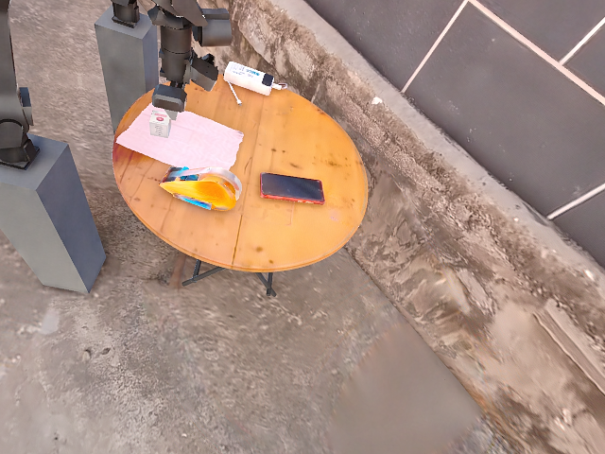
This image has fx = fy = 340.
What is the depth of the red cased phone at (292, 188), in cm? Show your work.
Real size ~ 17.0 cm
Edges: (260, 184), (324, 192)
Size in pixels = sqrt((324 - 260)**2 + (192 - 184)**2) = 64 px
Distance = focal length * real size / size in pixels = 340 * 17.0 / 64 = 90.3 cm
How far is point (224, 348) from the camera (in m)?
1.15
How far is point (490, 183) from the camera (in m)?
1.04
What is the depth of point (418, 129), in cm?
113.3
